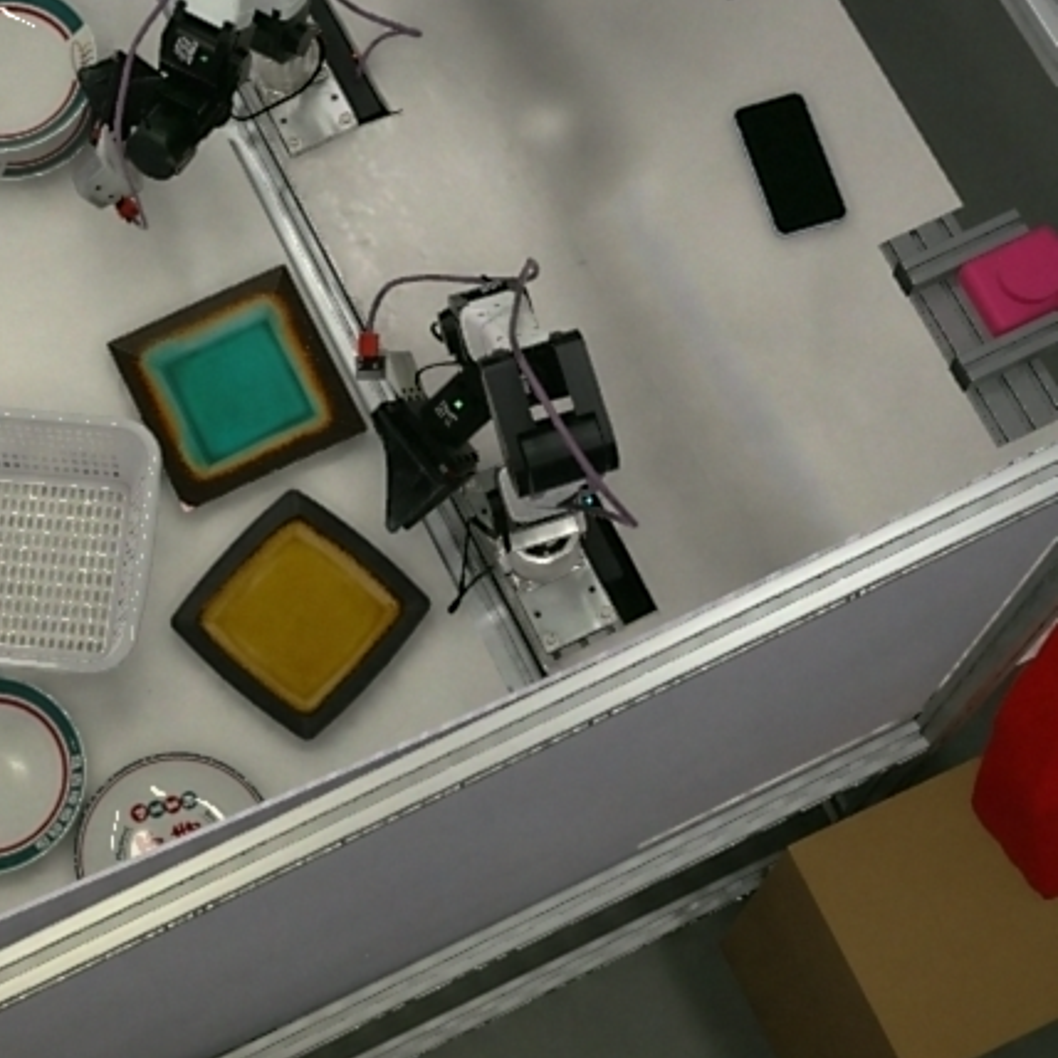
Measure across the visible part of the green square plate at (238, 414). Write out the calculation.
Actual size ≈ 20.7 cm
Edge pixels: (197, 300), (276, 472)
Size in pixels = √((276 - 197)² + (472 - 300)²) = 189 px
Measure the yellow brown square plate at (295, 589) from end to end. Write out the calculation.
Actual size ≈ 20.4 cm
Edge pixels: (233, 689), (367, 539)
Size in pixels = √((367 - 233)² + (689 - 539)²) = 201 px
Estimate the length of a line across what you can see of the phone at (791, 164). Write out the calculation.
Actual size ≈ 8.1 cm
Edge pixels: (754, 178), (825, 152)
Size in pixels = √((825 - 754)² + (178 - 152)²) = 76 px
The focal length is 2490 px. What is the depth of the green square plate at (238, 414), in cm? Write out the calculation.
Depth = focal length · actual size / size in pixels = 2490 · 20.7 / 189 = 272.7 cm
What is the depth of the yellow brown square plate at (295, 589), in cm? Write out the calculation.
Depth = focal length · actual size / size in pixels = 2490 · 20.4 / 201 = 252.7 cm
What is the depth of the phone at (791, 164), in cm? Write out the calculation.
Depth = focal length · actual size / size in pixels = 2490 · 8.1 / 76 = 265.4 cm
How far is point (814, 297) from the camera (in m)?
2.581
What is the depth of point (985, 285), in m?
2.535
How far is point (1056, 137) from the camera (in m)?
3.434
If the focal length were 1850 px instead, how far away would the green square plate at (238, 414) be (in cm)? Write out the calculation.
Depth = focal length · actual size / size in pixels = 1850 · 20.7 / 189 = 202.6 cm
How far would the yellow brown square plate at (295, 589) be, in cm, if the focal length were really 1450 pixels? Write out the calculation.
Depth = focal length · actual size / size in pixels = 1450 · 20.4 / 201 = 147.2 cm
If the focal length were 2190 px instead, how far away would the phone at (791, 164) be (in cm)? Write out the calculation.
Depth = focal length · actual size / size in pixels = 2190 · 8.1 / 76 = 233.4 cm
